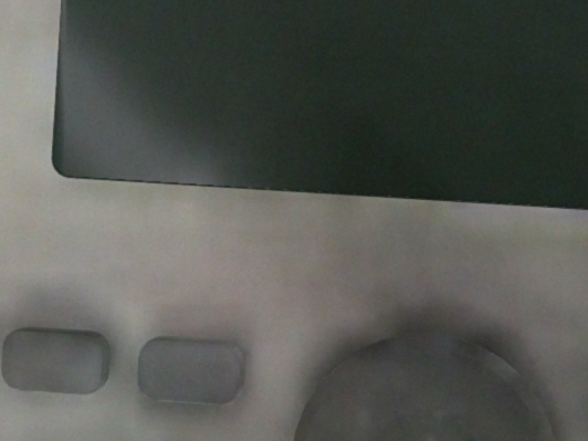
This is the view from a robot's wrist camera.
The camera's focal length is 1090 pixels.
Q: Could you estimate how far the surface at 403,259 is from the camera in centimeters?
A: 8.3 centimeters
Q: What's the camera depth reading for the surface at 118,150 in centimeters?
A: 8.5 centimeters
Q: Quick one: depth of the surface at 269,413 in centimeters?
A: 8.4 centimeters
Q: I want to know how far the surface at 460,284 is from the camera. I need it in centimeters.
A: 8.2 centimeters
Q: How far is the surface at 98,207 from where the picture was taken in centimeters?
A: 8.5 centimeters
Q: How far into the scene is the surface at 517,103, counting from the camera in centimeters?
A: 8.1 centimeters
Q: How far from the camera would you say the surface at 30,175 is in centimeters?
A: 8.6 centimeters
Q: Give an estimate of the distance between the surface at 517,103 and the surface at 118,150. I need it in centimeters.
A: 3.1 centimeters
